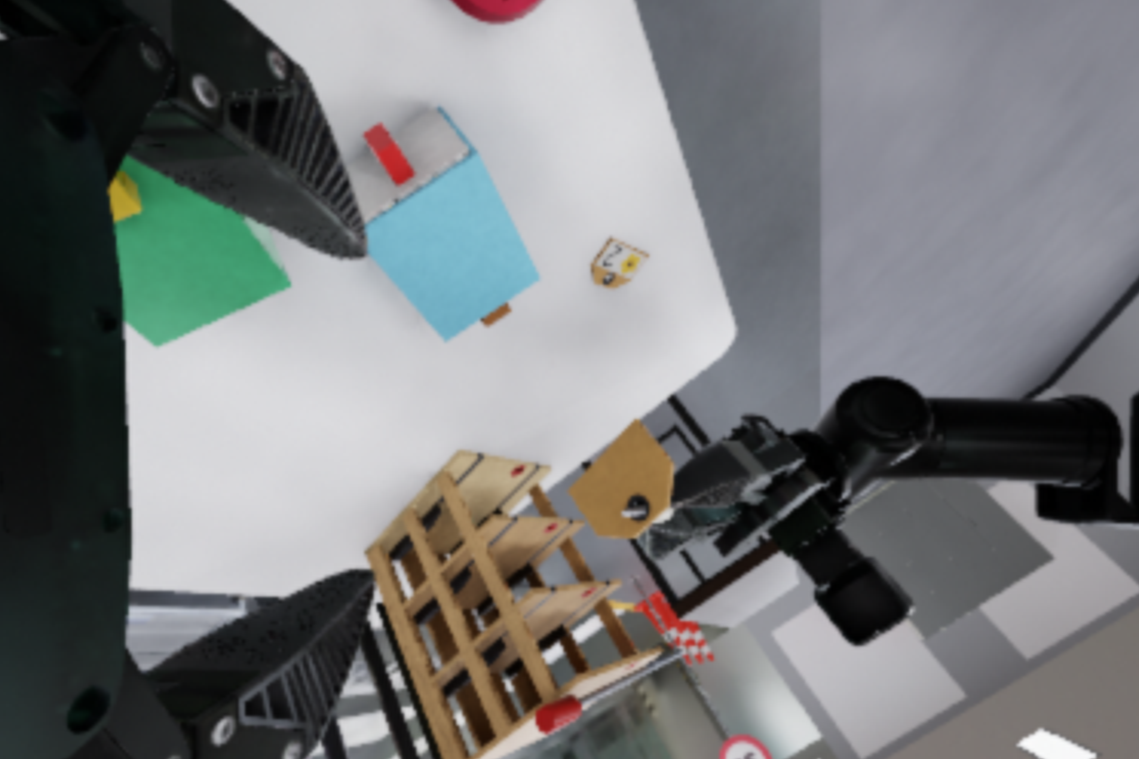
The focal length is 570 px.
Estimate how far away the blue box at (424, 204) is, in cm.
35.5
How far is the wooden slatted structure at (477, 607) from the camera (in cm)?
62.4
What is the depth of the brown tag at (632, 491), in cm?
28.5
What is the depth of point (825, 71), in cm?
151.0
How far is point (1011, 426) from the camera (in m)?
0.476
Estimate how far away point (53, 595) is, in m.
0.064
